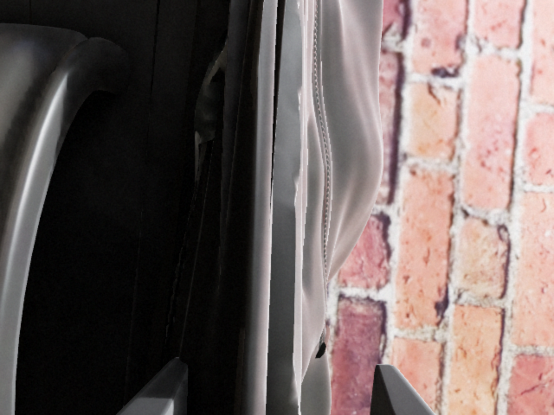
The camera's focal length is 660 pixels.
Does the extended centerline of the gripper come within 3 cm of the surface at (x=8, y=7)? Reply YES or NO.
NO
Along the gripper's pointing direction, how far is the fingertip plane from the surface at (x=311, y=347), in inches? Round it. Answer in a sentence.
Counting only the direction the gripper points, the surface at (x=311, y=347) is ahead of the jaw tips by 6 in.
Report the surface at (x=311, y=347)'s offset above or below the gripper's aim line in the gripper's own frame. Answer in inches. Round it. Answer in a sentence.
The up/down offset of the surface at (x=311, y=347) from the tool axis, in the gripper's own frame, is 5 in down.
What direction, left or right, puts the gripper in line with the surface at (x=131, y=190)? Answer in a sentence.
To line up with the surface at (x=131, y=190), the gripper must shift left.
